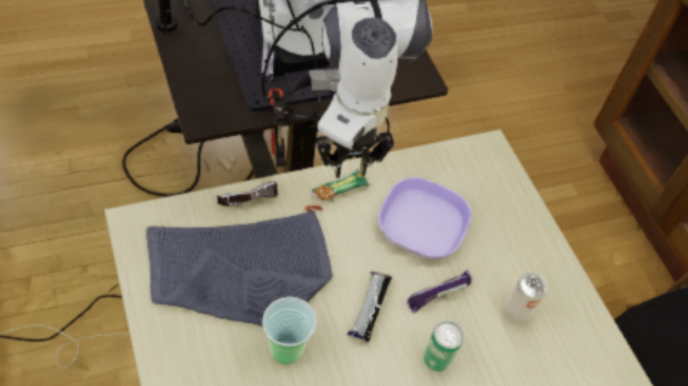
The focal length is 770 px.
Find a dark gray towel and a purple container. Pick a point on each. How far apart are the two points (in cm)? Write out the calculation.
Dark gray towel: pixel (295, 249), depth ≈ 154.1 cm
Purple container: pixel (431, 205), depth ≈ 165.9 cm
Difference in the image plane ≈ 29.2 cm
Depth difference = 165.9 − 154.1 = 11.8 cm
Distance = √(difference in the image plane² + depth difference²) = √(29.2² + 11.8²) = 31.5 cm
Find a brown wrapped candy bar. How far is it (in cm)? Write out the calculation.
Position in the image: (236, 199)
Opposite edges: (217, 200), (277, 187)
Apparent size = √((277 − 217)² + (200 − 187)²) = 61 px
Actual size ≈ 12.4 cm
Distance = focal length × actual size / apparent size = 770 × 12.4 / 61 = 156.5 cm
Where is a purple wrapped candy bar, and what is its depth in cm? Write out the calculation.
Position in the image: (414, 300)
Opposite edges: (409, 305), (470, 275)
Apparent size = √((470 − 409)² + (305 − 275)²) = 68 px
Actual size ≈ 14.0 cm
Distance = focal length × actual size / apparent size = 770 × 14.0 / 68 = 158.5 cm
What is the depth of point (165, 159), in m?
2.51
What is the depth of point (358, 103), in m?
1.22
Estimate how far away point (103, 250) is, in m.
2.27
